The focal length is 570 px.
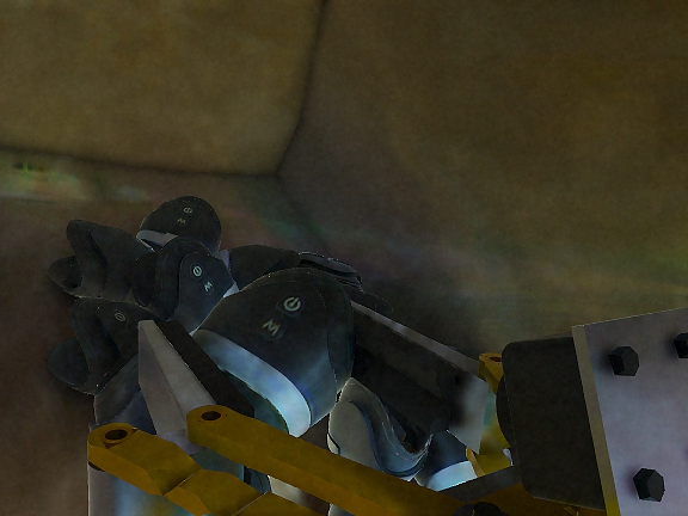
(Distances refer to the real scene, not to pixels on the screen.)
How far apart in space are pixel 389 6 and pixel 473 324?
0.812ft

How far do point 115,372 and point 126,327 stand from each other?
0.085 feet

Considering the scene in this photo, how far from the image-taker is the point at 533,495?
0.280 ft

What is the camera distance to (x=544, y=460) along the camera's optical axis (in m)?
0.082

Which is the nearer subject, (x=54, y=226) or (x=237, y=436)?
(x=237, y=436)

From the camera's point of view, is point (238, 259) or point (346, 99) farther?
point (346, 99)

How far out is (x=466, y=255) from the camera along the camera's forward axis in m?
0.356

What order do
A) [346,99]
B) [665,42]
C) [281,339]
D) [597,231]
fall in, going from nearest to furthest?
[281,339]
[665,42]
[597,231]
[346,99]

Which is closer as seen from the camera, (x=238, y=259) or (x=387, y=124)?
(x=238, y=259)

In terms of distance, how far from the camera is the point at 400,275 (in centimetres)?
41.0

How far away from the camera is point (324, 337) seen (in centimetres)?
19.1

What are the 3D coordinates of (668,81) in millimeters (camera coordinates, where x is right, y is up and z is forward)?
(136, 74, 235)

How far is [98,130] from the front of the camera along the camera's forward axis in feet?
1.648

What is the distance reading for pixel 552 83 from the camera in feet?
0.960

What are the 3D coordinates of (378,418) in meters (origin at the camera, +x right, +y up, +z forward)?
(0.016, -0.073, 0.259)

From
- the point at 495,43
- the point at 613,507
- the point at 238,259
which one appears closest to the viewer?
the point at 613,507

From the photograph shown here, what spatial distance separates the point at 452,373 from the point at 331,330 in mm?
47

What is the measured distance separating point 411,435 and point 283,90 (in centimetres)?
37.8

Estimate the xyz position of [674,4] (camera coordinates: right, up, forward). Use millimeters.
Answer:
(136, 104, 230)

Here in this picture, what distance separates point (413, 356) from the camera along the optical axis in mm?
175

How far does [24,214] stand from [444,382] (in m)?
0.352

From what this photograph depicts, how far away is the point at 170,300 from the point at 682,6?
0.278 m

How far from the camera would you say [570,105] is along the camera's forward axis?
11.13 inches
